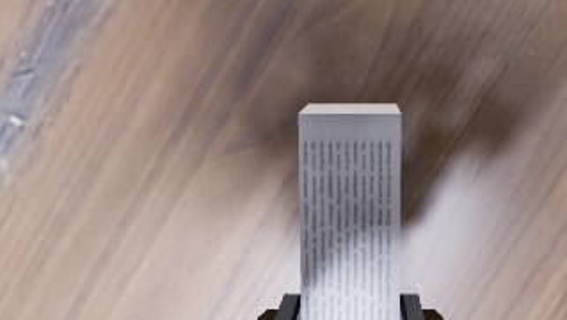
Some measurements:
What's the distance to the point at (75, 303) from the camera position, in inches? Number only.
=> 10
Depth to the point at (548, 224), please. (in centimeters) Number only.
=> 20
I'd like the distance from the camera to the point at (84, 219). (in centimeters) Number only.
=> 23
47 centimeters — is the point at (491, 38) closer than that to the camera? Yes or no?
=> Yes.
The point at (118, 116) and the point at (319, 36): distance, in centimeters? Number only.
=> 9
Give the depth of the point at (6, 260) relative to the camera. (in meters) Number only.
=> 0.24
